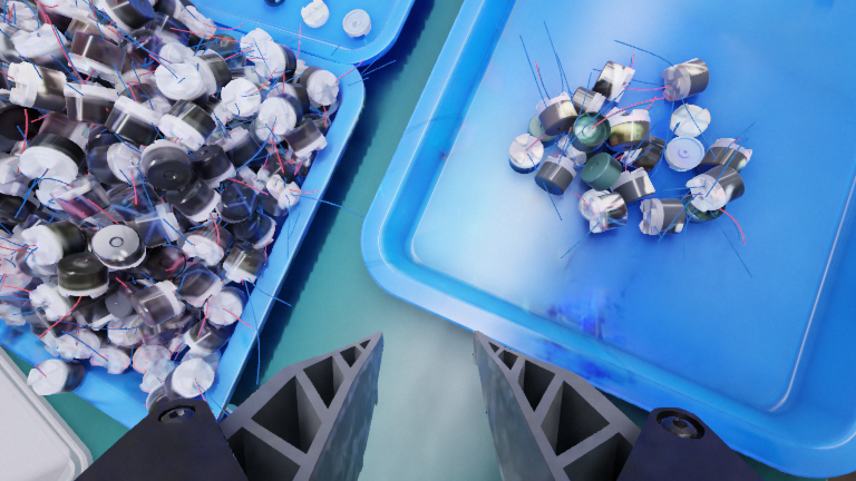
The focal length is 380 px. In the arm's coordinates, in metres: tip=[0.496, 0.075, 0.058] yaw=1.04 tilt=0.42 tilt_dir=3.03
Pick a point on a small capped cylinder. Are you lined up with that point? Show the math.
Small capped cylinder: pixel (26, 80)
Going straight down, the gripper lands at: (460, 334)
Gap right in the picture ≈ -0.184 m
Gap up in the picture ≈ 0.114 m
Picture right, in the arm's axes = (cos(yaw), sin(yaw)) = (cos(1.04), sin(1.04)) = (0.506, 0.862)
Picture up, in the arm's axes = (-sin(yaw), cos(yaw)) = (-0.862, 0.506)
Move = gap right × picture right + gap up × picture up = -0.184 × (0.506, 0.862) + 0.114 × (-0.862, 0.506) = (-0.191, -0.101) m
Target = tip + move = (0.496, 0.075) + (-0.191, -0.101) = (0.305, -0.026) m
Length of the move = √((-0.191)² + (-0.101)²) = 0.216 m
Lined up (within 0.02 m)? 0.216 ≥ 0.02, so no
